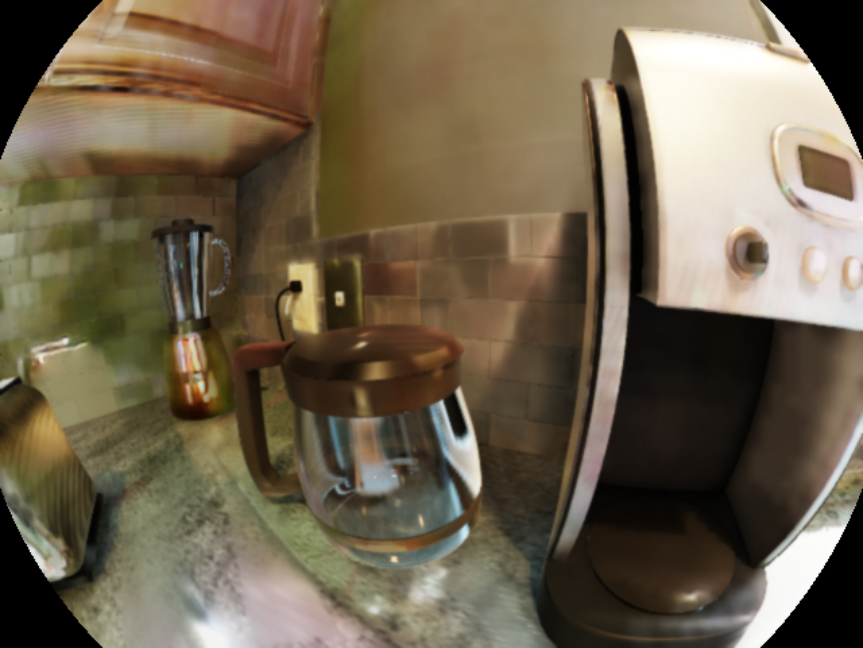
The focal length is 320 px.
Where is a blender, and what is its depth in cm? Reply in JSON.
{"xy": [188, 385], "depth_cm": 42.1}
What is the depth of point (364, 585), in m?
0.19
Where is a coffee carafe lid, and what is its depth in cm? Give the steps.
Position in the image: (426, 344)
Opposite edges: (284, 358), (463, 346)
Size in pixels = √((463 − 284)² + (358 − 346)²) = 179 px
Actual size ≈ 11.8 cm
Depth = focal length × actual size / size in pixels = 320 × 11.8 / 179 = 21.1 cm
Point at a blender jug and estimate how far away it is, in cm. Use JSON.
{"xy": [188, 278], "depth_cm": 42.0}
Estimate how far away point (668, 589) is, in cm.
11.8
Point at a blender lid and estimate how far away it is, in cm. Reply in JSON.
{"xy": [189, 227], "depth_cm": 40.1}
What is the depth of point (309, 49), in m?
0.40
